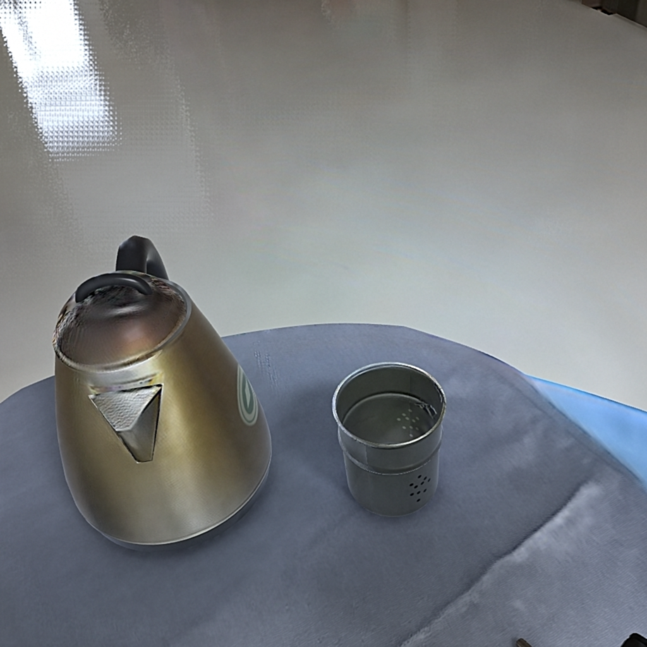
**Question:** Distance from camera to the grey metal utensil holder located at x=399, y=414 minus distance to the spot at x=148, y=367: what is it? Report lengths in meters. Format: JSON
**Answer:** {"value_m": 0.134}

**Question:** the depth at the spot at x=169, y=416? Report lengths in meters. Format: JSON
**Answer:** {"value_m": 0.514}

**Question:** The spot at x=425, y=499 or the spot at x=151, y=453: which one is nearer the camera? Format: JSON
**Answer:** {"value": "spot at x=151, y=453"}

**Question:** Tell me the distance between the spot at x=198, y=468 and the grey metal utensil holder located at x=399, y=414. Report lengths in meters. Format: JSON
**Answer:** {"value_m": 0.180}

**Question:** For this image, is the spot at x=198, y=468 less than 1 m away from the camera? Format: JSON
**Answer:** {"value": true}

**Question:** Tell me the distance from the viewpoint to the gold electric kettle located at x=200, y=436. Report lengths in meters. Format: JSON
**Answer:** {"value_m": 0.534}

